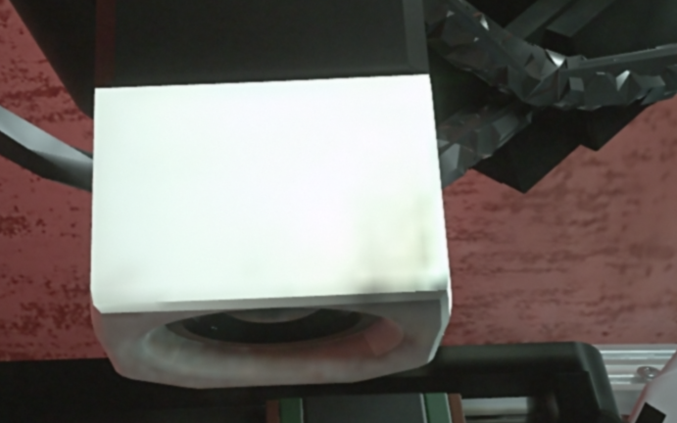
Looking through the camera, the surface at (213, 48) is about 10 cm away.
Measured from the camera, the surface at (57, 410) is 17 cm away.
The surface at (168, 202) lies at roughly 9 cm from the camera.
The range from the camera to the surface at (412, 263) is 9 cm.
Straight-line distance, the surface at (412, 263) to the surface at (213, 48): 3 cm.
